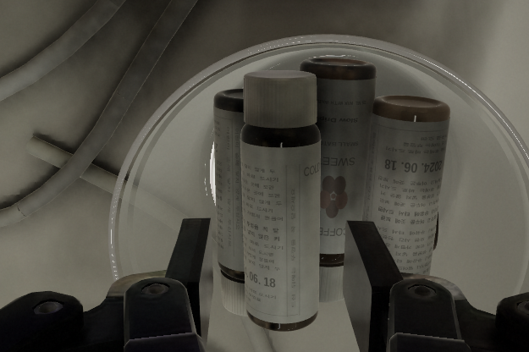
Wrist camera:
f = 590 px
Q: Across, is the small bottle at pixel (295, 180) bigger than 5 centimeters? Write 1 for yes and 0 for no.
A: 0
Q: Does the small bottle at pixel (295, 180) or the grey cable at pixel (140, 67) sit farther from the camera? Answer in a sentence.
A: Of the two, the small bottle at pixel (295, 180) and the grey cable at pixel (140, 67), the farther is the grey cable.
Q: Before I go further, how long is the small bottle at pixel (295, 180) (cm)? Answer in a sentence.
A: Judging from the image, the small bottle at pixel (295, 180) is about 7.8 centimeters long.
